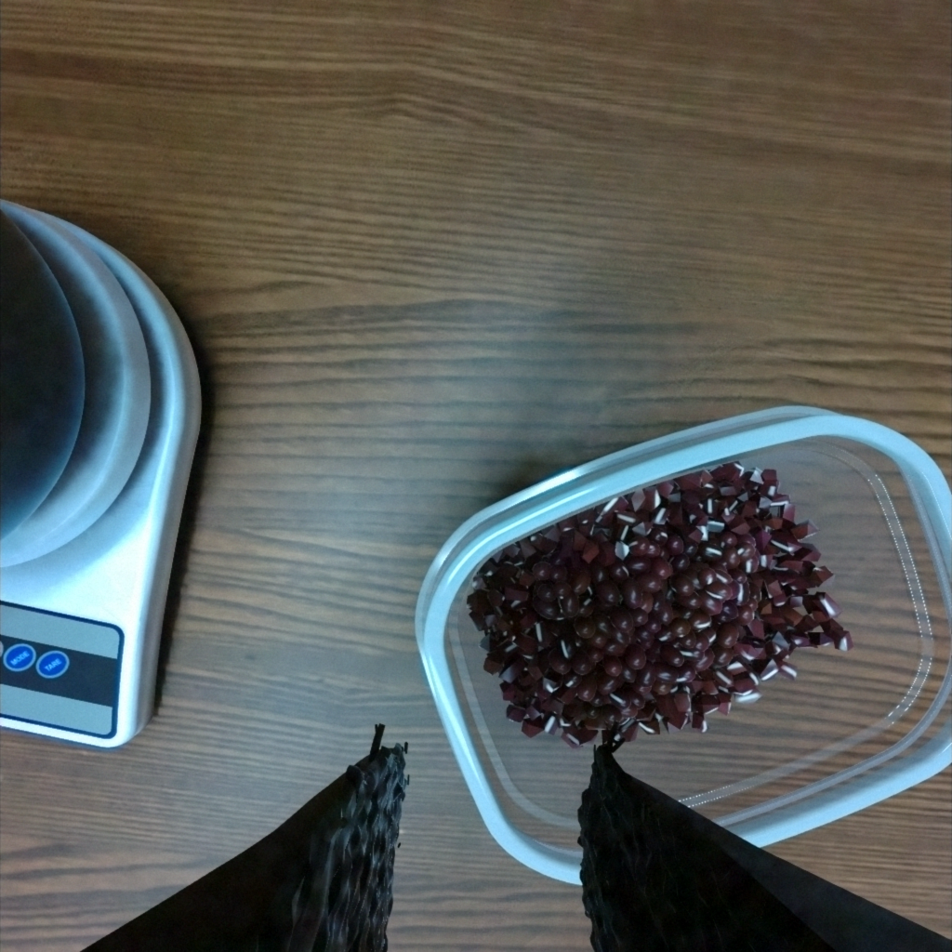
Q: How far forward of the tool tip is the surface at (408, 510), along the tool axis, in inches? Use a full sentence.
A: Along where the gripper points, the separation between its tips and the surface at (408, 510) is 4.4 inches.
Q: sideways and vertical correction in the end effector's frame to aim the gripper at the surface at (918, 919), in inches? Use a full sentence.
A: The sideways and vertical offset from the gripper's axis to the surface at (918, 919) is 8.6 inches right and 6.2 inches down.
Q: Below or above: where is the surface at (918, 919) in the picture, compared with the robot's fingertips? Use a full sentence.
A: The surface at (918, 919) appears below the robot's fingertips in the picture.
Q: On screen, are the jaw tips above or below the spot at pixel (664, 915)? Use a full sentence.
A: The jaw tips appear above the spot at pixel (664, 915) in the photo.
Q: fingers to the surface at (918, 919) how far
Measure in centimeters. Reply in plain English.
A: Straight-line range from the fingertips to the surface at (918, 919): 29.7 centimeters.
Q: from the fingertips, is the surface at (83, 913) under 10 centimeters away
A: nope
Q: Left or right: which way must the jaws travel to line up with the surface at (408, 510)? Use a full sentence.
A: Relative to the end effector, the surface at (408, 510) falls on the left.
